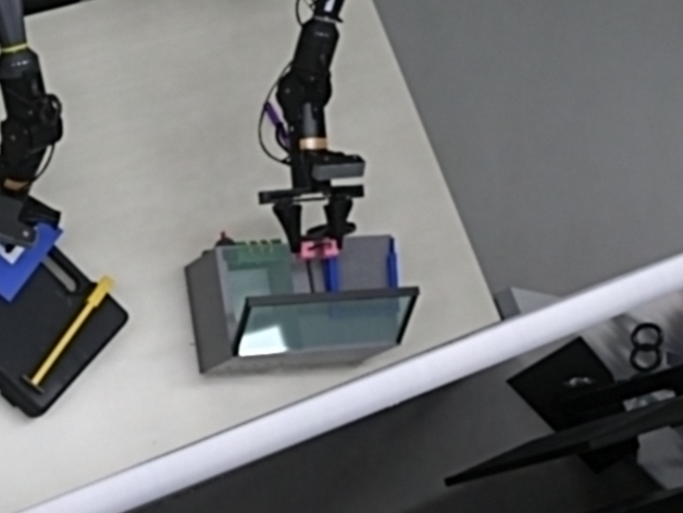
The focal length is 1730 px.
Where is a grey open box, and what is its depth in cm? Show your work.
Position in the image: (268, 289)
Edge pixels: (191, 315), (397, 284)
Size in pixels = √((397 − 191)² + (315 − 284)²) = 208 px
Physical size ≈ 32.1 cm
Distance from the camera = focal length × physical size ÷ size in pixels = 1730 × 32.1 ÷ 208 = 267.0 cm
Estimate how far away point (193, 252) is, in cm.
269.9
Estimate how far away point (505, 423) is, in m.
2.87
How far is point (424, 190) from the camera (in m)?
2.90
